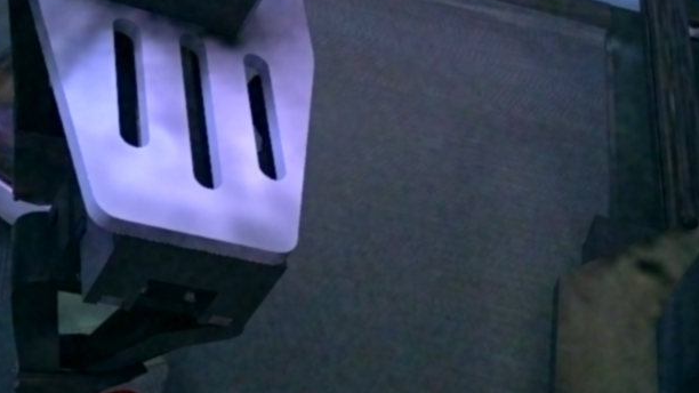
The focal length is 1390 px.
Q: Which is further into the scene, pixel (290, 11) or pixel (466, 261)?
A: pixel (466, 261)
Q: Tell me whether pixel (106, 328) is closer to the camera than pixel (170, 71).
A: Nope.
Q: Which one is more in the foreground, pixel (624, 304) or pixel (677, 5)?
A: pixel (624, 304)
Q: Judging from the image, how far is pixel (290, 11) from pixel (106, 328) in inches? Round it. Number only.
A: 4
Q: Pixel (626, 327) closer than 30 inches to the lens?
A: Yep.
